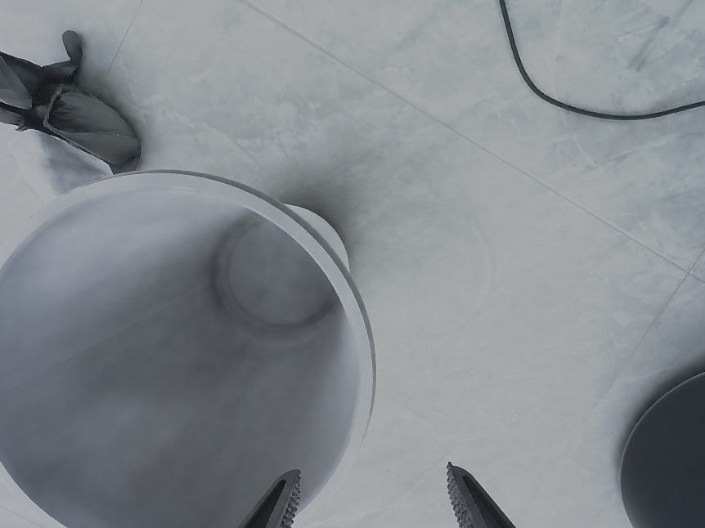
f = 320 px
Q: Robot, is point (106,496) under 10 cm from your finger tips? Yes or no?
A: No.
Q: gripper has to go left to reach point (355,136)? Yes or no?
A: Yes.
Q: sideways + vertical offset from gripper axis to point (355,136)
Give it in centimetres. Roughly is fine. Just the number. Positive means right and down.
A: (-2, -24)
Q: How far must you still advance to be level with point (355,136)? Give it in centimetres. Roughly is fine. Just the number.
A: 25
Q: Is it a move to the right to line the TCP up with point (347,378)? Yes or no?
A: No.
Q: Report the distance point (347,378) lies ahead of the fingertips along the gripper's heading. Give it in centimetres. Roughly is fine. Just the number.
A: 10
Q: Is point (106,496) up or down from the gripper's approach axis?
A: down
